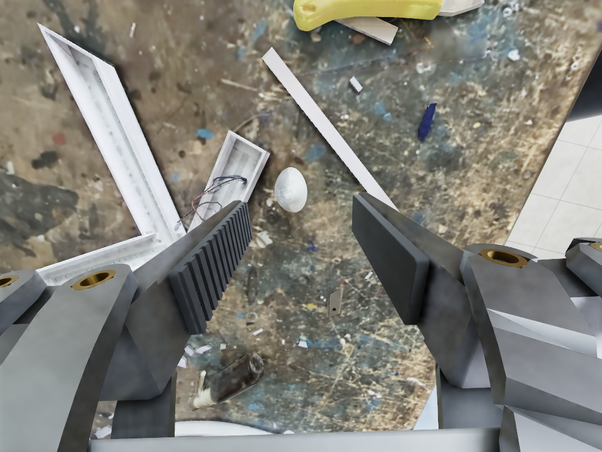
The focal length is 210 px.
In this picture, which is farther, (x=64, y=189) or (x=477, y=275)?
(x=64, y=189)

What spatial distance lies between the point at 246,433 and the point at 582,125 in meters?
1.940

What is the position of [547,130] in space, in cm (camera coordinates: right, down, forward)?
(26.6, -10.2, 22.1)

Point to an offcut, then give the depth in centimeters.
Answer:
(365, 24), 20.2 centimeters

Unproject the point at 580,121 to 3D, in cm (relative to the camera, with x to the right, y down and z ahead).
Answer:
(146.4, -54.7, 107.6)

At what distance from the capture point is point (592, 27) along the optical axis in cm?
19.9

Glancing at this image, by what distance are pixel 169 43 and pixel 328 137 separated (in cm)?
19.3

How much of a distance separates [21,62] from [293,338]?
453 millimetres

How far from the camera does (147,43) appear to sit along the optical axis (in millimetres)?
215

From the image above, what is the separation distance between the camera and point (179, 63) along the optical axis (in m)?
0.219

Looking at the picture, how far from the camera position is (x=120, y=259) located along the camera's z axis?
0.884ft

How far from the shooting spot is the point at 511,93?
214mm

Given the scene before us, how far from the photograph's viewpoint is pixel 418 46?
8.18 inches

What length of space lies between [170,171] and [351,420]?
44.8 cm

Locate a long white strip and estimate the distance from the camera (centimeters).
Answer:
(272, 56), 21.1 centimeters

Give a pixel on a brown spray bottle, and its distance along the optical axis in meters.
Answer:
(218,387), 0.278 meters

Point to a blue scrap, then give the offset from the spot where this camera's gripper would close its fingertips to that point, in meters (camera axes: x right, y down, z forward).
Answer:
(428,123), offset (0.137, -0.104, 0.109)

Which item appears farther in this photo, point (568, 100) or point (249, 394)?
point (249, 394)

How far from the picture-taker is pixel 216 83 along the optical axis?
0.222m

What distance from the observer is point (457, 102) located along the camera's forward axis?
0.218m
